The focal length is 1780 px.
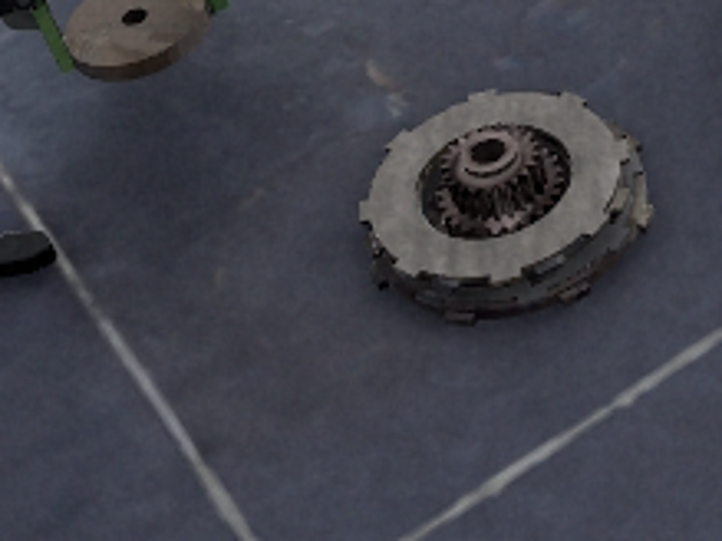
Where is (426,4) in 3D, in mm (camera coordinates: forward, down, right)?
(793, -119, 29)

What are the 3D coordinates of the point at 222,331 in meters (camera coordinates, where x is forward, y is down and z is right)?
(0.689, 0.023, -0.052)

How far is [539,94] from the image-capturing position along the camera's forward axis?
70.3 centimetres

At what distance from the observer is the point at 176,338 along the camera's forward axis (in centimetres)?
69.4

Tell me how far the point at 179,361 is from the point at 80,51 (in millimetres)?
163

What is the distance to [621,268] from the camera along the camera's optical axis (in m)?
0.652

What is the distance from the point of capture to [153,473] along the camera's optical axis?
65.1 centimetres

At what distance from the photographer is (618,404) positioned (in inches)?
24.03

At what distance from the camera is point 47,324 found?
0.720 metres

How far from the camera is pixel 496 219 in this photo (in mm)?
665

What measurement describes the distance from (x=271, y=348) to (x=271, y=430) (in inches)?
1.56

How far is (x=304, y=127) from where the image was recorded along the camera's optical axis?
0.759 m
